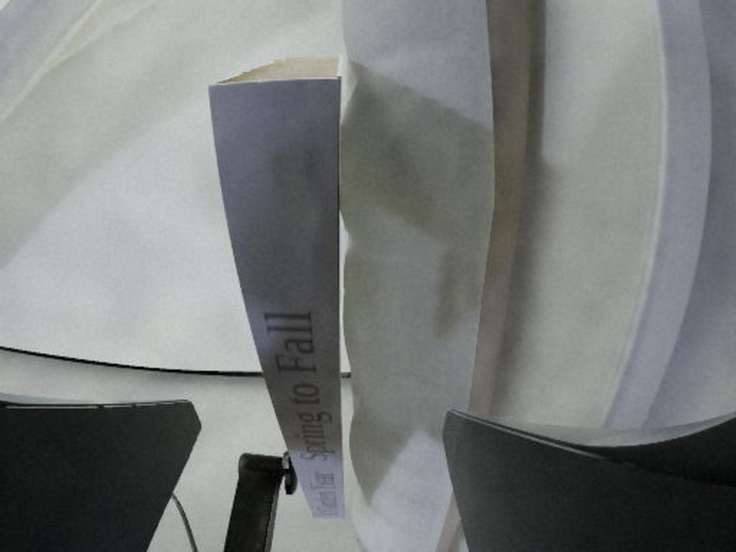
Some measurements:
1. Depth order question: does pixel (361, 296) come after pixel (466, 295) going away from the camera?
Yes.
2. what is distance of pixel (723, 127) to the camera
0.063 meters.
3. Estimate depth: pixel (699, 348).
0.088 meters.
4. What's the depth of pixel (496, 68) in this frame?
0.081 meters.
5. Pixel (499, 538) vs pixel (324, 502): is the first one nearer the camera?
Yes.
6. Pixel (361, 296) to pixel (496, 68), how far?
0.094 meters.
